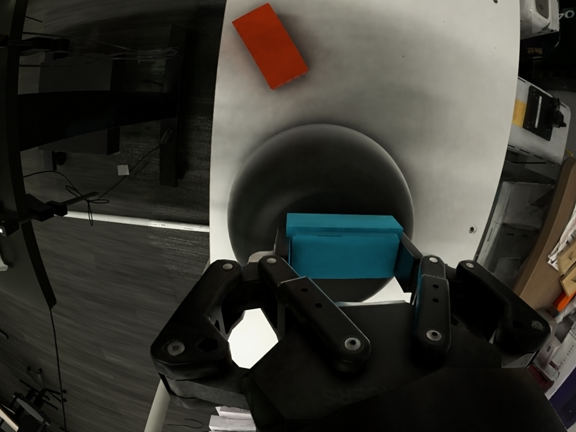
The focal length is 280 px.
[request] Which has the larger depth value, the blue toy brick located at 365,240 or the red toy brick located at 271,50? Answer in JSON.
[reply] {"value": "red toy brick"}
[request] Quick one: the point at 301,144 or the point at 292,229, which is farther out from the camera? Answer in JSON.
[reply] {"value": "point at 301,144"}
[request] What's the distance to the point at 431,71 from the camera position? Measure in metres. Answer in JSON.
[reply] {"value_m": 0.202}
